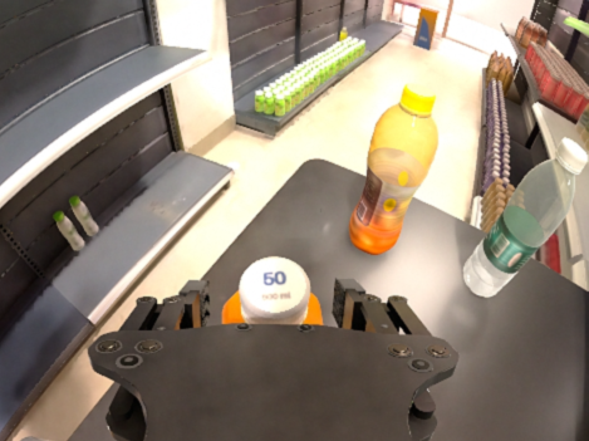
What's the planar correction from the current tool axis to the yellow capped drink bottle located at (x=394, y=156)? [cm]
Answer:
11.7 centimeters right, 7.4 centimeters up
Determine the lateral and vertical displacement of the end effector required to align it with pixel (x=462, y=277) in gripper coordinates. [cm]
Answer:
26.2 centimeters right, 7.1 centimeters down
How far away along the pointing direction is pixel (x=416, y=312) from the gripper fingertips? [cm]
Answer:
around 19.8 centimeters
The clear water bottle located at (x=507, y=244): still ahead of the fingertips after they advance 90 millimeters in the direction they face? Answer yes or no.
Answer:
yes
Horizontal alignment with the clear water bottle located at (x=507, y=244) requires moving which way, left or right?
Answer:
right
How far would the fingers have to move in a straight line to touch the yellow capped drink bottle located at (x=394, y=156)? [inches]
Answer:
around 8.2 inches
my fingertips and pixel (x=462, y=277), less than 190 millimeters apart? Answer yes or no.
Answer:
no
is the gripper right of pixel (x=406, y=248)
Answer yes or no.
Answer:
no
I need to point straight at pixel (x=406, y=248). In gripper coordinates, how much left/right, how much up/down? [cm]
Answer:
18.7 centimeters right, 3.8 centimeters down
